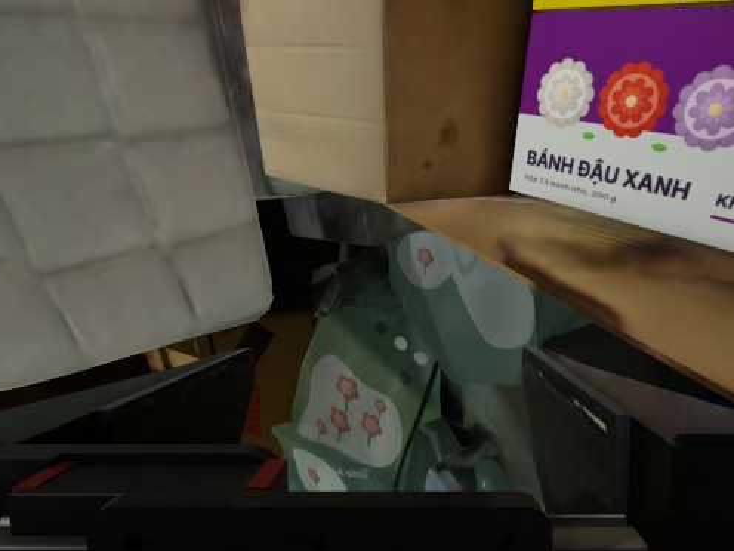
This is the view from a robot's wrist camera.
pixel [662, 288] above/below tool axis (wrist cam) (centimeters; count up as positive)	2.5
pixel [512, 193] offset from fingertips (centimeters; count right and up and forward as positive)	9.5, 10.5, 29.5
remaining end effector advance to pixel [296, 61] (centimeters)	22.7
required vertical end effector shift to pixel [296, 61], wrist frame (centimeters; count up as positive)	19.9
pixel [296, 61] side relative to gripper (left/right)	left
TCP advance needed to reach pixel [662, 288] (centimeters)	10.9
